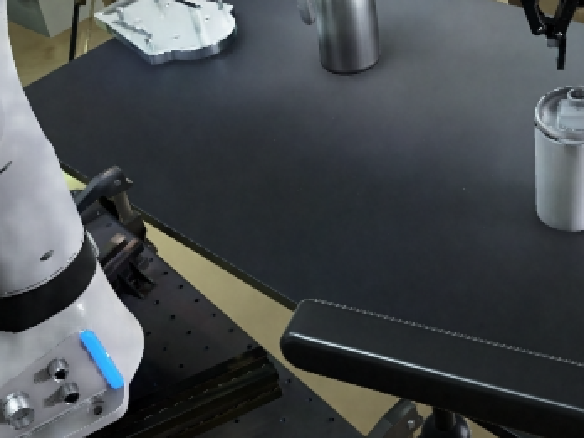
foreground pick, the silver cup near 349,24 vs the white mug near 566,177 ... The white mug
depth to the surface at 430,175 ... 1.11 m
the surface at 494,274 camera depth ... 0.97 m
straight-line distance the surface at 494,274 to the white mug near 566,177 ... 0.13 m
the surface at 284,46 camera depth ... 1.40 m
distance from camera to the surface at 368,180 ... 1.12 m
